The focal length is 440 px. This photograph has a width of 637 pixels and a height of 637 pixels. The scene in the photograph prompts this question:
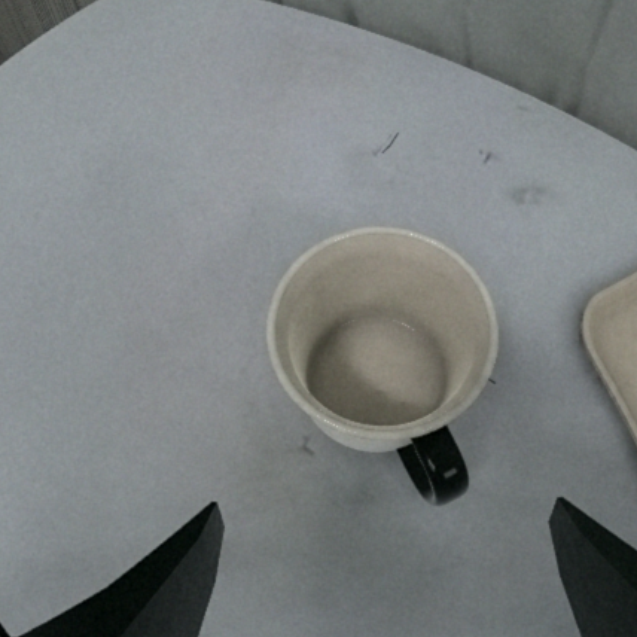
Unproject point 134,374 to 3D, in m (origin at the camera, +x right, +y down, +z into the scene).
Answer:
(-0.099, 0.032, 0.223)

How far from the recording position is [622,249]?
229mm

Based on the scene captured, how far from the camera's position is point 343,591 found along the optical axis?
6.84 inches

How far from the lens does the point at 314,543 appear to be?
0.184m

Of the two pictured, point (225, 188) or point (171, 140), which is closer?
point (225, 188)

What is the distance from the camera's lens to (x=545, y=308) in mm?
220

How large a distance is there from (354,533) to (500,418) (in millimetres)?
88

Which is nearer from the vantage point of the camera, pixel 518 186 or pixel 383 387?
pixel 383 387

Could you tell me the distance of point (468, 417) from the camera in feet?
0.661

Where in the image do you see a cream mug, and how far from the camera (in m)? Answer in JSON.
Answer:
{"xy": [420, 347], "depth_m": 0.212}

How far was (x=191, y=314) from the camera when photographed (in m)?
0.236

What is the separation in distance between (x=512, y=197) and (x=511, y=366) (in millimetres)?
113

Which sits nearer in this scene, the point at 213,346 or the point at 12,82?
the point at 213,346

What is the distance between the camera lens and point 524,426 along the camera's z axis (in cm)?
19.6

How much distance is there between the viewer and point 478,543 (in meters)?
0.176

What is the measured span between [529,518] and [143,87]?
1.367ft

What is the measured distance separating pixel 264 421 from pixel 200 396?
35 mm

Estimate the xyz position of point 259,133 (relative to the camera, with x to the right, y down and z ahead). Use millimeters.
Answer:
(-44, -129, 290)
